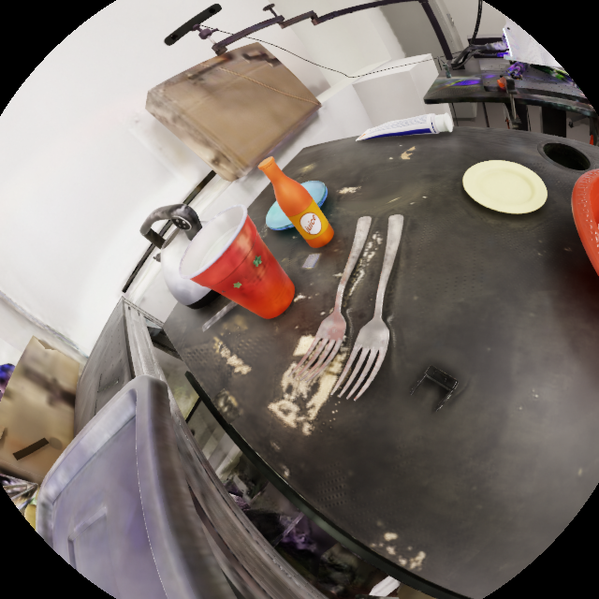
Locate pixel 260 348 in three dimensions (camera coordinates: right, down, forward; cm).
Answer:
(-3.8, 4.8, 23.1)

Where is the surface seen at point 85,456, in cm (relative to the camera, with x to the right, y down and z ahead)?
(-18.7, 13.7, 11.9)

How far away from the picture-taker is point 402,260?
0.644ft

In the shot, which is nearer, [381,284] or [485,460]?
[485,460]

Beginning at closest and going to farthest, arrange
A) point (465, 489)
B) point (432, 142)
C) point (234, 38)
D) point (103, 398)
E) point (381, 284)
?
1. point (465, 489)
2. point (381, 284)
3. point (103, 398)
4. point (432, 142)
5. point (234, 38)

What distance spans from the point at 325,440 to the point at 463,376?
4.09 inches

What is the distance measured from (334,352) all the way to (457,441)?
0.358 feet

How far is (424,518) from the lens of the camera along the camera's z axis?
8.7cm

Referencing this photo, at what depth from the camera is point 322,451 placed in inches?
5.80

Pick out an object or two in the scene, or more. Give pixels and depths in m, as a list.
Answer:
- yellow plate [502, 194]: 0.163 m
- red cup [206, 260]: 0.222 m
- orange bottle [294, 202]: 0.216 m
- fork [336, 324]: 0.197 m
- carton [249, 108]: 0.598 m

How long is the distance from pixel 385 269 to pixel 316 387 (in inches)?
4.40

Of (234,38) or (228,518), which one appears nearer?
(228,518)

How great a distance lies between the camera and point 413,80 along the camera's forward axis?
700 millimetres

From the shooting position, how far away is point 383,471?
11.9 cm

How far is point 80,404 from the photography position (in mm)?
293

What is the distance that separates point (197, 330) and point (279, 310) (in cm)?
14.6

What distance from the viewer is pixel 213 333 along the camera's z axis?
28.6 cm

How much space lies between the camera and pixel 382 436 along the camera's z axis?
133 mm
